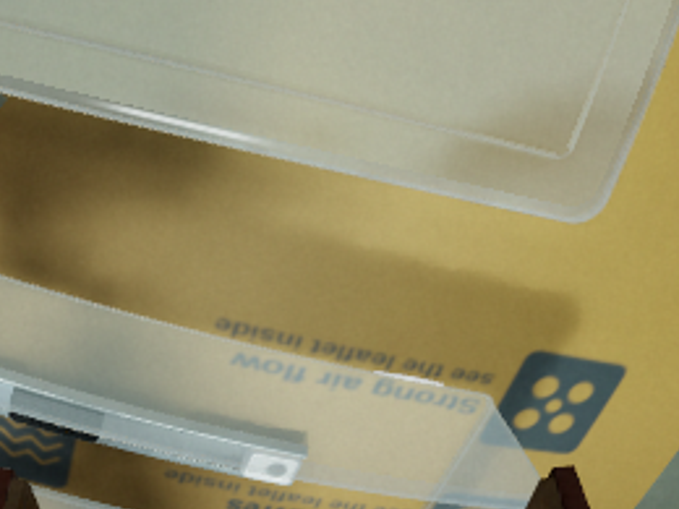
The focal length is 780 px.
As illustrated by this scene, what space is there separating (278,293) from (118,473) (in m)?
0.101

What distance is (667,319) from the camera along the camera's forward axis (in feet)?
0.865

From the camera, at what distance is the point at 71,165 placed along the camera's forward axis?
0.690 feet

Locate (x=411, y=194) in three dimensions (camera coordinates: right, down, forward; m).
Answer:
(0.021, -0.017, 0.226)

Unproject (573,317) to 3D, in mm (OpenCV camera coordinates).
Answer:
(79, 23, 257)

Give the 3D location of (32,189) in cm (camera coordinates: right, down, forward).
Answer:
(-8.9, -1.7, 21.3)

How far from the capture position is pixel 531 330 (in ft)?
0.845

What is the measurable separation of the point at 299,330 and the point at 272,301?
14 millimetres

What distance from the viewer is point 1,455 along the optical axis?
268mm

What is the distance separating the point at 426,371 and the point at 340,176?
0.263 ft

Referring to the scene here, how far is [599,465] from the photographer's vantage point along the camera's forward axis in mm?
300

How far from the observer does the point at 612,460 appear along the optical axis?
11.79 inches

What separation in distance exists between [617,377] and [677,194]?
7.5cm

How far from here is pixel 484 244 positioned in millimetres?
238

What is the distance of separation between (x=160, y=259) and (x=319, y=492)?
11.7cm

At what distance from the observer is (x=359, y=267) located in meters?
0.237

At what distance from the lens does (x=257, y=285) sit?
237 millimetres
